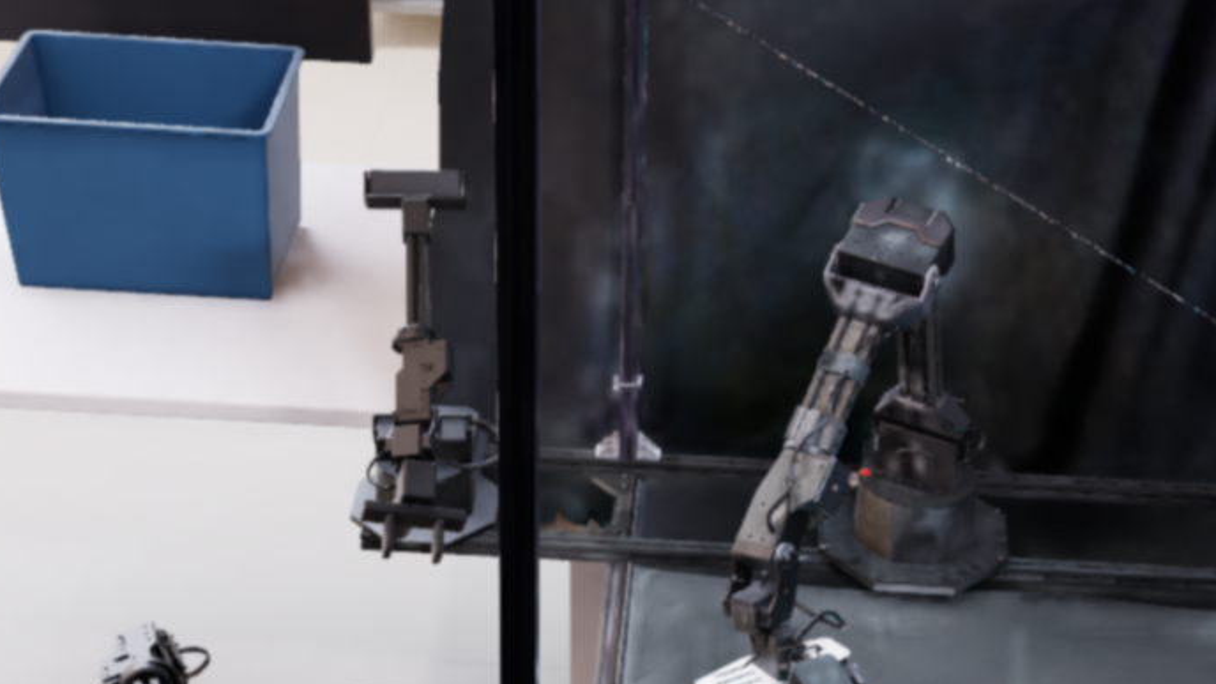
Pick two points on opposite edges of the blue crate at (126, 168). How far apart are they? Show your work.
Physical span ≈ 33.5 cm
Edges: (129, 293), (144, 37)
Span in pixels = √((144 − 129)² + (293 − 37)²) = 256 px
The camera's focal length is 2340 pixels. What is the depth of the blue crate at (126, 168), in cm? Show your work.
Distance = focal length × physical span / span in pixels = 2340 × 33.5 / 256 = 306.2 cm
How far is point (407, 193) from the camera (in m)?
2.371
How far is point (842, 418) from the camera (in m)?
2.148
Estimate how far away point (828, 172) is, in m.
2.467
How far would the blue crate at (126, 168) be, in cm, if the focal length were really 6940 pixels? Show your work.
Distance = focal length × physical span / span in pixels = 6940 × 33.5 / 256 = 908.2 cm
